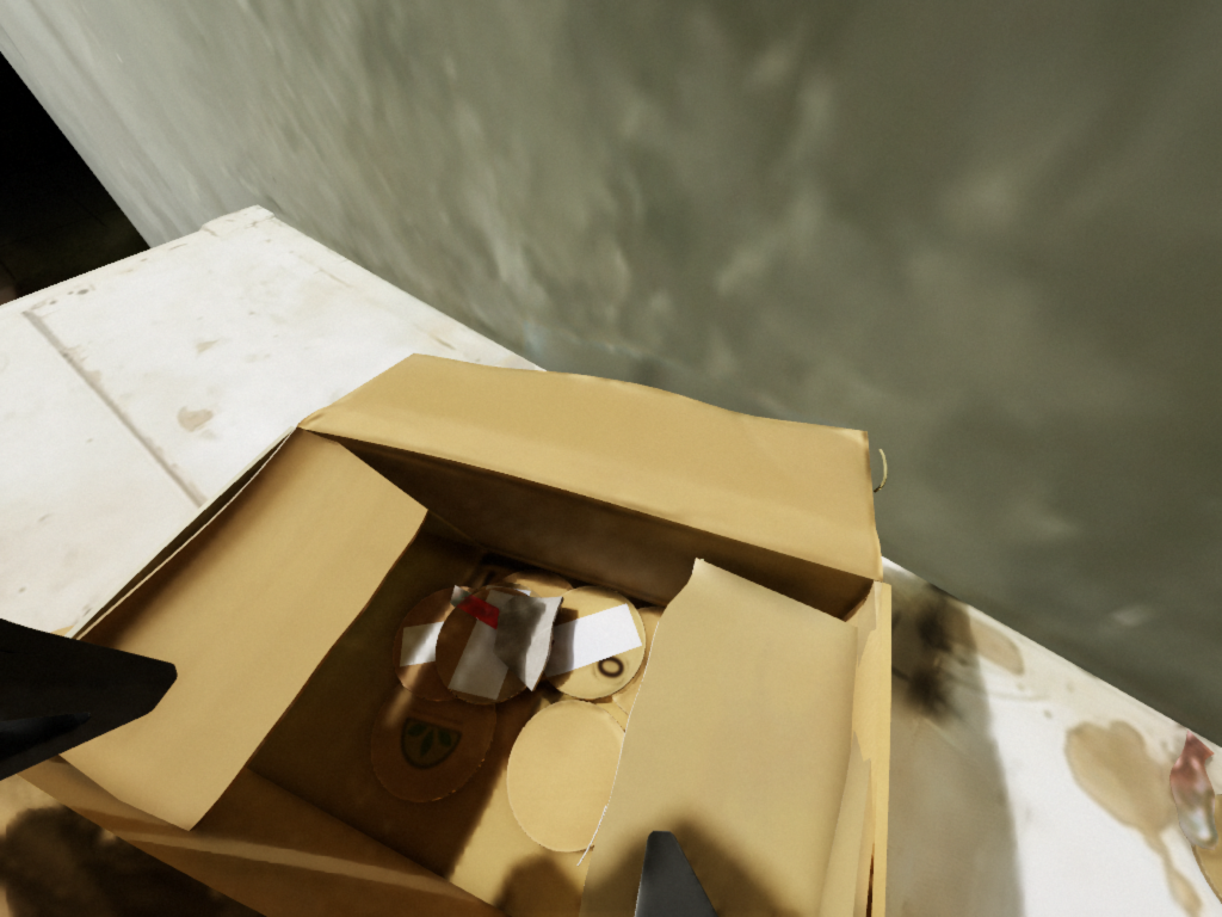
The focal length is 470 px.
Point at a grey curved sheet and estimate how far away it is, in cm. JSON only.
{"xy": [522, 614], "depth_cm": 23.6}
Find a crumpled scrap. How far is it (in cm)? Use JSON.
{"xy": [1195, 804], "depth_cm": 20.5}
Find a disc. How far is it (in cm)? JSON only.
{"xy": [408, 757], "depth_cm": 21.0}
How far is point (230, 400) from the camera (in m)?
0.358
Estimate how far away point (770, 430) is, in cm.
21.1
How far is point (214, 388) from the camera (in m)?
0.365
